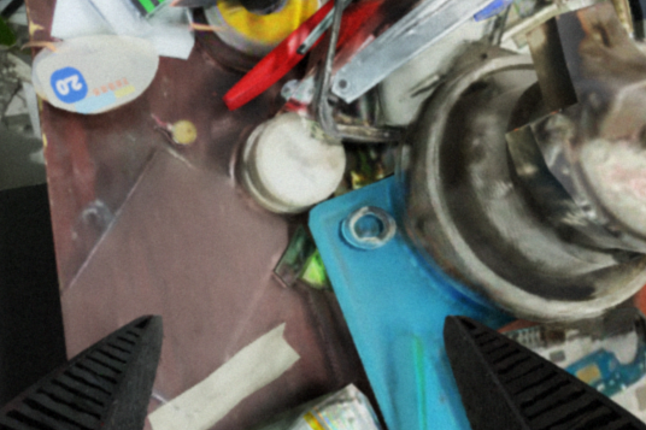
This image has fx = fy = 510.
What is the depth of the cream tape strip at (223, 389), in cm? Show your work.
Actual size ≈ 1.5 cm
Edge pixels: (212, 373), (234, 405)
Apparent size = √((234 - 212)² + (405 - 373)²) = 39 px
Depth = focal length × actual size / apparent size = 510 × 1.5 / 39 = 19.6 cm
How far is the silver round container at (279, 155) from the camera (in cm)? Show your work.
Actual size ≈ 4.1 cm
Edge pixels: (251, 133), (328, 195)
Apparent size = √((328 - 251)² + (195 - 133)²) = 99 px
Depth = focal length × actual size / apparent size = 510 × 4.1 / 99 = 21.1 cm
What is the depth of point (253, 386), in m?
0.202
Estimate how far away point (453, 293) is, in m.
0.207
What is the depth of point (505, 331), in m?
0.191
